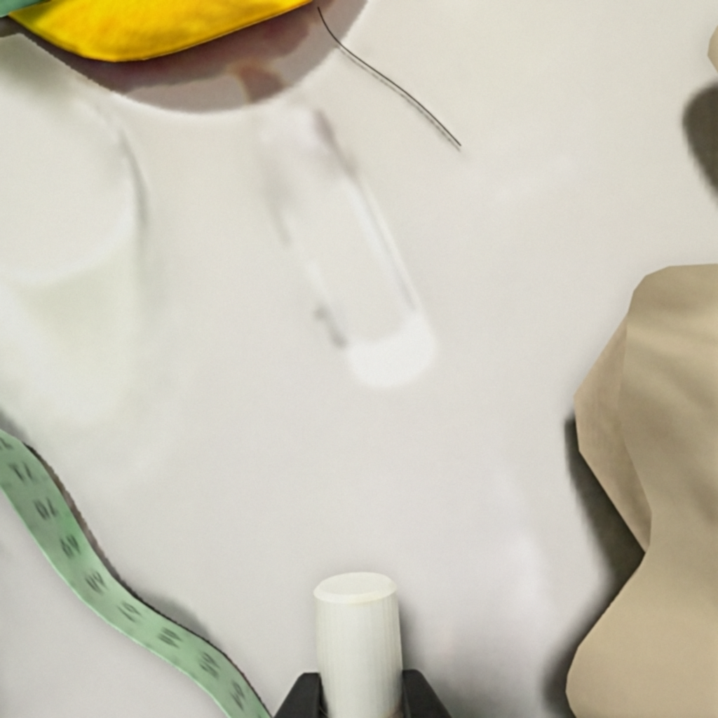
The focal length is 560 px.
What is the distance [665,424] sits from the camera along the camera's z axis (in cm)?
10.1

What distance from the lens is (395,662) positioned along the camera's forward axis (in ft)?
0.30

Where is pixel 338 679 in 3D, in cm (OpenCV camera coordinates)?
(-0.3, 5.2, 9.0)

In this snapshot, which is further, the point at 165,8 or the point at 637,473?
the point at 165,8

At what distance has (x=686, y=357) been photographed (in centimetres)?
10.0

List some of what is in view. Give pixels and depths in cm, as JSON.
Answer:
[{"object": "green tape measure", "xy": [31, 485], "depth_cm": 12.2}]

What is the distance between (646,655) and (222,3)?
0.539 feet

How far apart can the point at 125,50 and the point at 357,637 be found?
13.8 cm

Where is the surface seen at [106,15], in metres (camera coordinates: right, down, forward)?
(-0.063, -0.085, 0.138)

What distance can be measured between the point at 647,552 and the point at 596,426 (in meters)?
0.03

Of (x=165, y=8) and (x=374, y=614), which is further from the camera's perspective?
(x=165, y=8)

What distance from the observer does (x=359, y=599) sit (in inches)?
3.57

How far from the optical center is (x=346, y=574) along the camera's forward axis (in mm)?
103

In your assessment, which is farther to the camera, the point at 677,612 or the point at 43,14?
the point at 43,14

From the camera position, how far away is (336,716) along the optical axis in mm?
90

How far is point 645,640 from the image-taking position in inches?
3.96

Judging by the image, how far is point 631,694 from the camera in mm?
99
